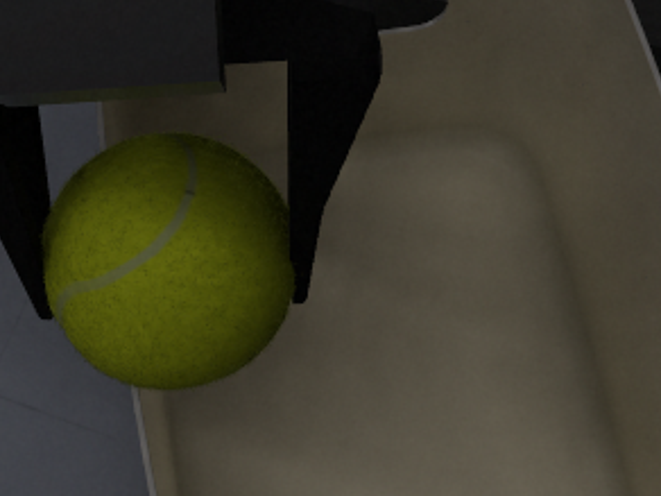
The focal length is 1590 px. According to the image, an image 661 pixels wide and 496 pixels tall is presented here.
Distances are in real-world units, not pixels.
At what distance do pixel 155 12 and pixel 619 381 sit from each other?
0.358 meters

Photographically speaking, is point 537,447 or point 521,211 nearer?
point 537,447

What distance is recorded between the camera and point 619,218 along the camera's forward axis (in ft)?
1.888

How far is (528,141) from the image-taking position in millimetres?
652

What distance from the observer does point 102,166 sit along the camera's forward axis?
390 mm

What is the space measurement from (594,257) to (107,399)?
195 mm

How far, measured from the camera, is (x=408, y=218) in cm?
65.5

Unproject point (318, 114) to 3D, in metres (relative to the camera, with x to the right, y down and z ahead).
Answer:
(-0.003, -0.030, 0.362)

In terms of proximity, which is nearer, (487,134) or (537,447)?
(537,447)

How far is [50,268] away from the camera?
0.390 metres

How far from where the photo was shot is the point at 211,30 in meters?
0.279

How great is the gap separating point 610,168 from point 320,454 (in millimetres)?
152

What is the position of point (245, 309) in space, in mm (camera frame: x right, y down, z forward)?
(-21, 15, 384)

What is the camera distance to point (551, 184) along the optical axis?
25.28 inches

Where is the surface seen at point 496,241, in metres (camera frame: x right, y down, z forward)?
(0.067, -0.003, 0.652)

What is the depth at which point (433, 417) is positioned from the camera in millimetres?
618

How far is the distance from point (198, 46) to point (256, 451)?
0.349m

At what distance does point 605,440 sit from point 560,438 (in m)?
0.017

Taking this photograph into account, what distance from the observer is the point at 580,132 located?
601 mm

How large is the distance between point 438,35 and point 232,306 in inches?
9.86
